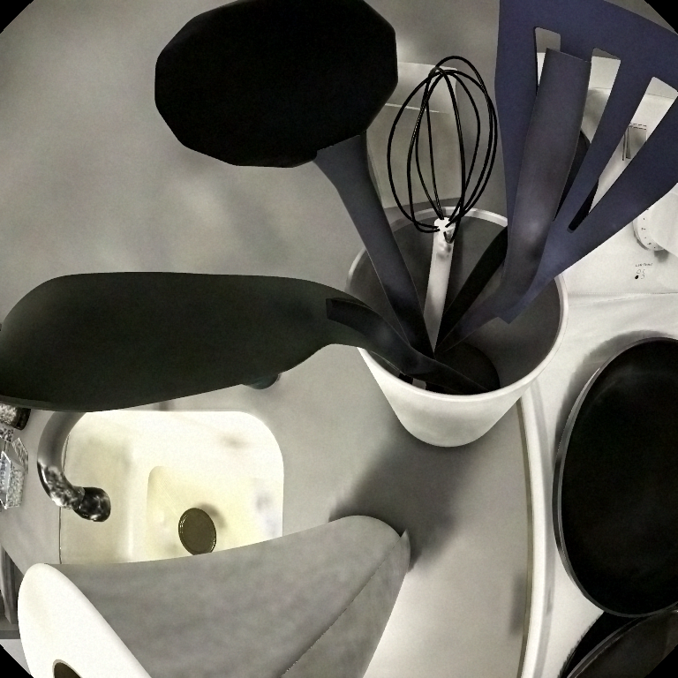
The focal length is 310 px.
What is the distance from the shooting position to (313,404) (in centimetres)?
34.4

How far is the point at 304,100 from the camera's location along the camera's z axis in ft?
0.27

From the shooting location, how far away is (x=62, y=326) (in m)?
0.07

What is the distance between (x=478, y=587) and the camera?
21.0 cm

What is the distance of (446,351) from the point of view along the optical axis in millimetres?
317

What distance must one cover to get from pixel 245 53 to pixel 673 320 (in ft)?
1.48

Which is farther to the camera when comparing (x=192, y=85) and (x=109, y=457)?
(x=109, y=457)

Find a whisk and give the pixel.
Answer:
[442, 258]

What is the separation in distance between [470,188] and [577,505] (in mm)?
308

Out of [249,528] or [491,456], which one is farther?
[249,528]

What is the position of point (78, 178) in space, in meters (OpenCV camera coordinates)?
(-0.248, -0.153, 0.198)

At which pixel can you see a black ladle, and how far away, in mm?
[239, 82], 74 mm

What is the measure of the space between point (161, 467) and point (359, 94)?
2.424 ft

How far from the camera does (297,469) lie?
12.45 inches

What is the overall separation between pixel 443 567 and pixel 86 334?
0.32m

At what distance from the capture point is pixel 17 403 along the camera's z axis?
0.146 ft

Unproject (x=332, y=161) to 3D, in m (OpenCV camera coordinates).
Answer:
(-0.003, -0.069, 0.109)

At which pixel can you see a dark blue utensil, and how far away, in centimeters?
(536, 186), 9.1 centimeters

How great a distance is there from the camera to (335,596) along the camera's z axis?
9.4cm

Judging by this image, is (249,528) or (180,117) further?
(249,528)

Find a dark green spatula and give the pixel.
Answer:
[117,316]
